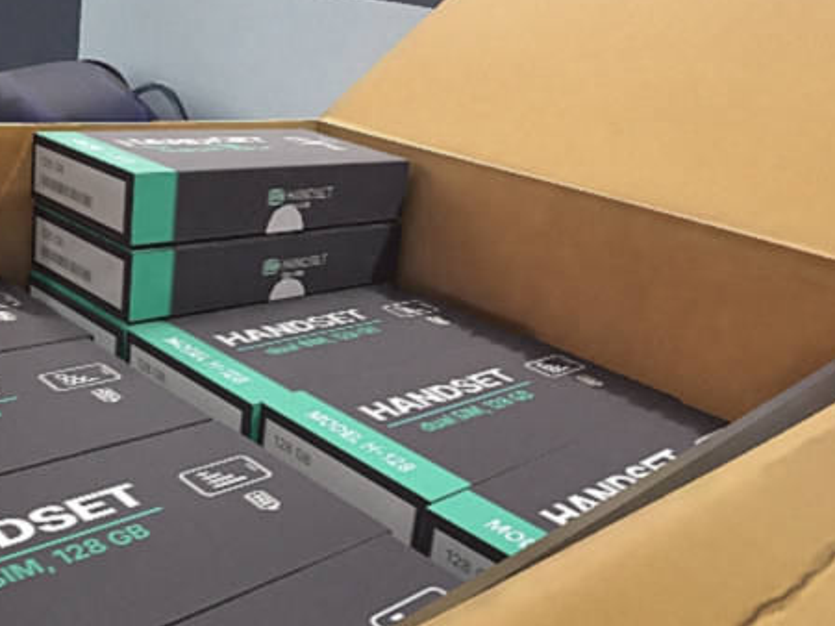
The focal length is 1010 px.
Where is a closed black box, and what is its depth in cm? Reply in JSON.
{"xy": [324, 263], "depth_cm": 60.5}
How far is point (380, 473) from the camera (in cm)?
40.4
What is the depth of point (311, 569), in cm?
33.2
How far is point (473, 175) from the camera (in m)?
0.61
